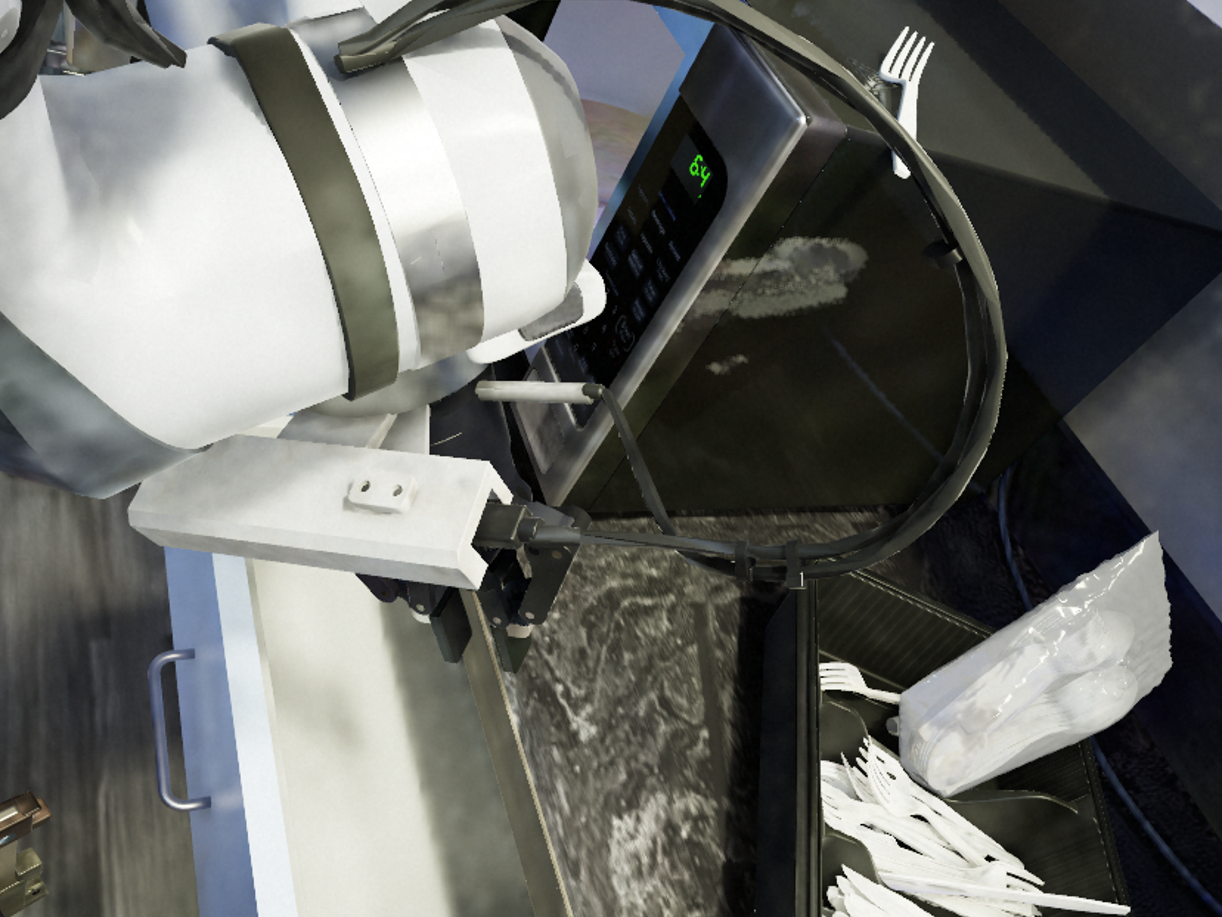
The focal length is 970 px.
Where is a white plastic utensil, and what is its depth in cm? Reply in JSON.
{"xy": [1027, 897], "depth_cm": 58.0}
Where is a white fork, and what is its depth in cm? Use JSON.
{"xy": [906, 120], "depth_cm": 52.5}
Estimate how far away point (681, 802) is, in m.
0.59
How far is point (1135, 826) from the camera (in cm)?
76.3
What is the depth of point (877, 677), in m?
0.74
